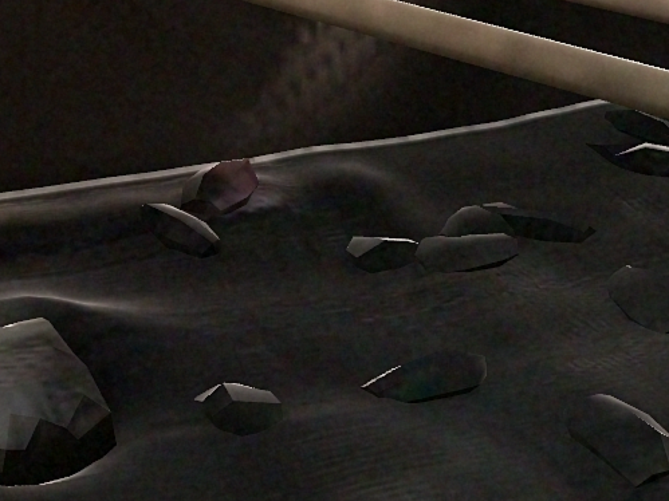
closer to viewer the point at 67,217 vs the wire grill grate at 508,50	the wire grill grate at 508,50
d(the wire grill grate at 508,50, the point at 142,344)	73 millimeters
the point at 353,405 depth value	174 millimeters
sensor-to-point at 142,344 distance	180 millimeters
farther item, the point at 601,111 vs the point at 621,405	the point at 601,111
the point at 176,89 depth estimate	231 millimeters
